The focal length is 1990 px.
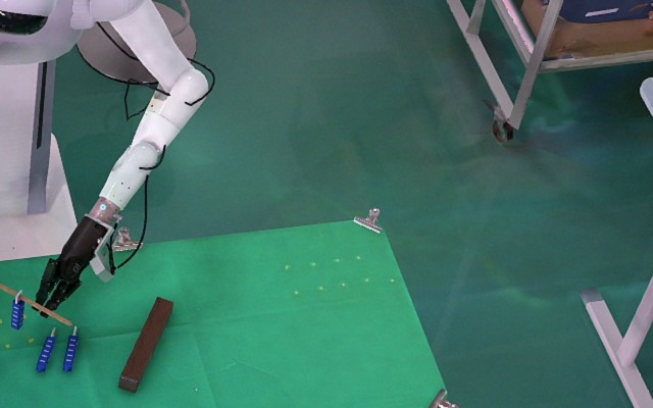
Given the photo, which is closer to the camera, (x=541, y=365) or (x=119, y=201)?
(x=119, y=201)

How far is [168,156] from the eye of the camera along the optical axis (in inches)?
237.07

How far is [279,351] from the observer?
4749mm

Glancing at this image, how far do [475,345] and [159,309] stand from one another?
1.322m

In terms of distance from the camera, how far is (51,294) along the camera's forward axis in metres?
4.749

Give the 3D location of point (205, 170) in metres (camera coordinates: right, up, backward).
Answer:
(-0.366, 0.100, -6.008)

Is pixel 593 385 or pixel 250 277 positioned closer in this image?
pixel 250 277

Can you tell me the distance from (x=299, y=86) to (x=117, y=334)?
1795 mm

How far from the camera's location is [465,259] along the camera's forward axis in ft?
19.510

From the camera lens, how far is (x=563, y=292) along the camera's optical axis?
5926 millimetres

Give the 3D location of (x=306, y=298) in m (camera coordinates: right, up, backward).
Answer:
(-0.049, -0.231, -4.870)

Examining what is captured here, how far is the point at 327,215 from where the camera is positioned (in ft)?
19.587

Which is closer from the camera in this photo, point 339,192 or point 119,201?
point 119,201

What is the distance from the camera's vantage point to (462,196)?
240.75 inches

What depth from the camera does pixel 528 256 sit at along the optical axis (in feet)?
19.672

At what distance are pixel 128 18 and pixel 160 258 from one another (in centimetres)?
68.4

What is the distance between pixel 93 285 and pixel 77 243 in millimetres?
267
